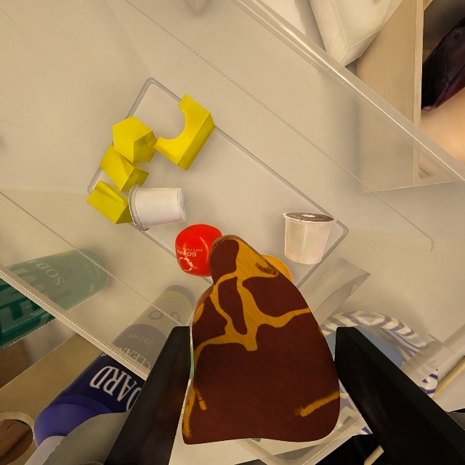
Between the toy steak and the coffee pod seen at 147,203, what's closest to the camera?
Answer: toy steak
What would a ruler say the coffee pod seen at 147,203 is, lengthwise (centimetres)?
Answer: 5.7
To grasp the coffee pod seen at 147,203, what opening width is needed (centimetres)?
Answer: 3.9
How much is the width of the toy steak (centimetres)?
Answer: 5.0
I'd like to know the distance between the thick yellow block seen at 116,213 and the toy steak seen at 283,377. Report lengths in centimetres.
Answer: 19.9
